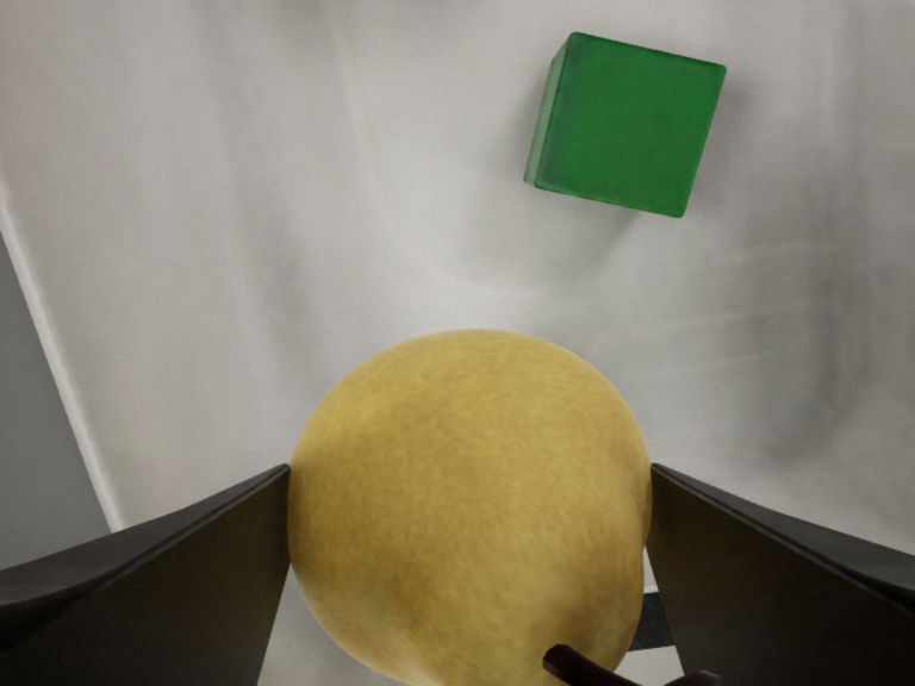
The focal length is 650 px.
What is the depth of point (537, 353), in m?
0.122
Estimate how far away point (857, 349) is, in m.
0.207
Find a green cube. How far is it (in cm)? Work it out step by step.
Location: (640, 107)
Opposite edges: (541, 106), (705, 143)
Size in pixels = √((705 - 541)² + (143 - 106)²) = 168 px
Physical size ≈ 4.4 cm
Distance = focal length · physical size / size in pixels = 650 · 4.4 / 168 = 17.0 cm
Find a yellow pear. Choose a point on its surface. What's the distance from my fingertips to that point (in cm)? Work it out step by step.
Where the fingertips would meet: pixel (465, 479), depth ≈ 13.1 cm
Yellow pear: pixel (467, 498), depth ≈ 9.1 cm
Forward = object depth - fingertip depth = 9.1 - 13.1 = -4.0 cm
Right of the fingertips ≈ 0.0 cm
Down from the fingertips ≈ -0.6 cm
Total distance = √(forward² + right² + down²) = √((-4.0)² + 0.0² + (-0.6)²) = 4.0 cm
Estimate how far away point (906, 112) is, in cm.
17.2
